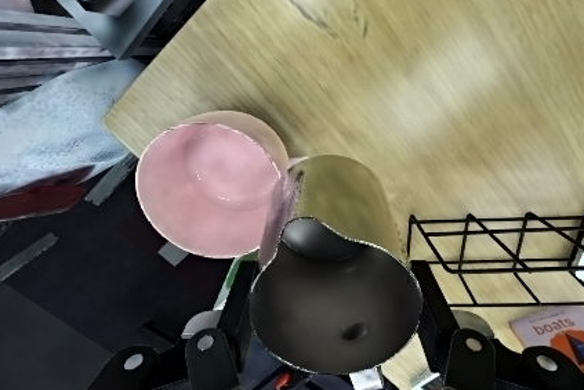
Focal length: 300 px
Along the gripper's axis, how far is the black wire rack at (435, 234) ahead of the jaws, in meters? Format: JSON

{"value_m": 0.14}

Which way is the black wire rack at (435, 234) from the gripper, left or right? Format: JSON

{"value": "right"}

